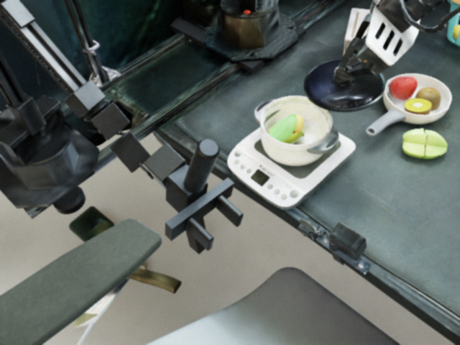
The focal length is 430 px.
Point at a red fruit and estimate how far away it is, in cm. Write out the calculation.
Position in the image: (397, 86)
Edges: (393, 79), (408, 94)
Apparent size = √((408 − 393)² + (94 − 79)²) = 21 px
Actual size ≈ 4.0 cm
Depth = focal length × actual size ÷ apparent size = 430 × 4.0 ÷ 21 = 81.9 cm
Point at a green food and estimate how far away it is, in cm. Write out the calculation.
Position in the image: (282, 133)
Edges: (278, 121), (291, 134)
Apparent size = √((291 − 278)² + (134 − 121)²) = 18 px
Actual size ≈ 3.1 cm
Depth = focal length × actual size ÷ apparent size = 430 × 3.1 ÷ 18 = 74.1 cm
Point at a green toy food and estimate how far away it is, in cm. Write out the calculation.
Position in the image: (432, 152)
Edges: (434, 158), (436, 132)
Apparent size = √((436 − 434)² + (158 − 132)²) = 26 px
Actual size ≈ 4.3 cm
Depth = focal length × actual size ÷ apparent size = 430 × 4.3 ÷ 26 = 71.1 cm
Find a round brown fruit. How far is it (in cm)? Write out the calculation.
Position in the image: (422, 93)
Edges: (420, 89), (439, 105)
Apparent size = √((439 − 420)² + (105 − 89)²) = 25 px
Actual size ≈ 4.5 cm
Depth = focal length × actual size ÷ apparent size = 430 × 4.5 ÷ 25 = 77.4 cm
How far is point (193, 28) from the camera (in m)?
1.010
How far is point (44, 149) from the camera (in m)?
0.696
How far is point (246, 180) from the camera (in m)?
0.714
